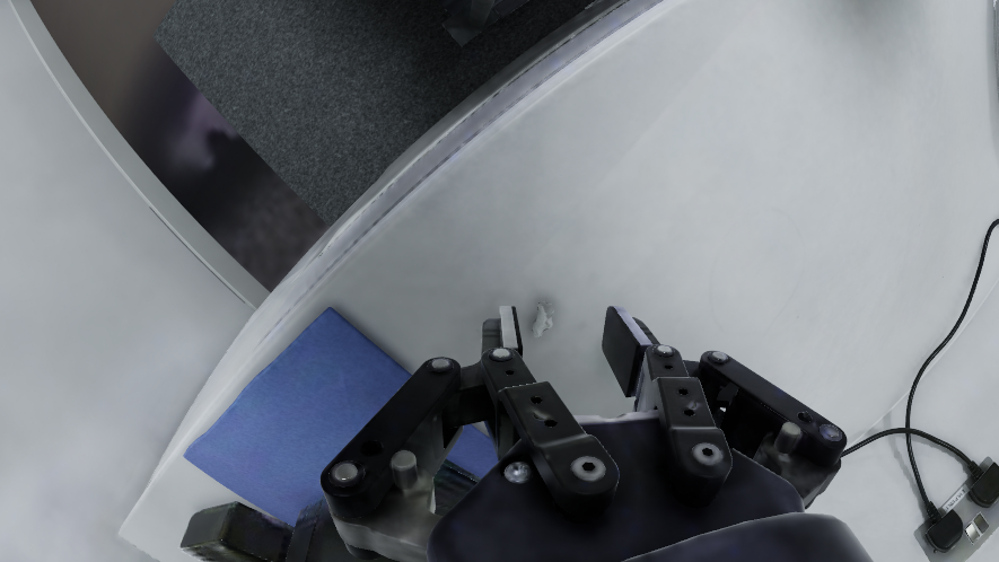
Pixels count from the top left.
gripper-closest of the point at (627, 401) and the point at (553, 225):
point at (553, 225)
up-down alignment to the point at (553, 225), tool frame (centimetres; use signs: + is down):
-3.5
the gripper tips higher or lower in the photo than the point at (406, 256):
lower
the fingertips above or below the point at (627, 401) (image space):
above
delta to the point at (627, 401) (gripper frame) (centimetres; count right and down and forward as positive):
6.4, 9.2, 6.2
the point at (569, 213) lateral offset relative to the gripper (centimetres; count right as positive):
1.0
